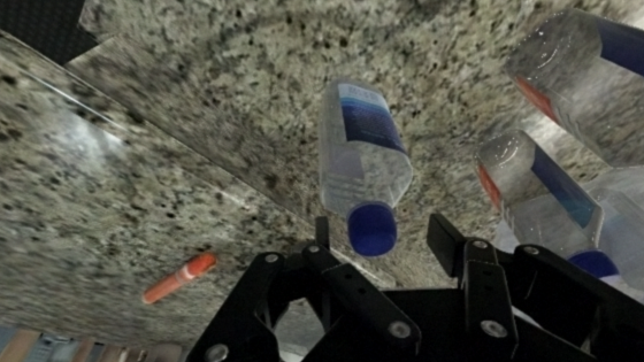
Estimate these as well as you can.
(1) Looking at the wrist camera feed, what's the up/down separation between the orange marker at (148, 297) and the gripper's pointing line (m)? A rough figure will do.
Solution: down: 0.13 m
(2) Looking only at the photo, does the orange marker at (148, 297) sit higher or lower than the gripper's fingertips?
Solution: lower
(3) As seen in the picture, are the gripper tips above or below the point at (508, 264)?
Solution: above
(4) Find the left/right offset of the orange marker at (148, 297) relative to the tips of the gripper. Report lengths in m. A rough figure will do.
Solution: left: 0.24 m
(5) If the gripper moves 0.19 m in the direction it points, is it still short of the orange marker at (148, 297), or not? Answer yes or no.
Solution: no
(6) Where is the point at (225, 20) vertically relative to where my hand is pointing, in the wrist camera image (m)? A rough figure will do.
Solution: up: 0.14 m
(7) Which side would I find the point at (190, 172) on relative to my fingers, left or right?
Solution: left
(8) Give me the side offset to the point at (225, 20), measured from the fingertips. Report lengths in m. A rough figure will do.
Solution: left: 0.11 m
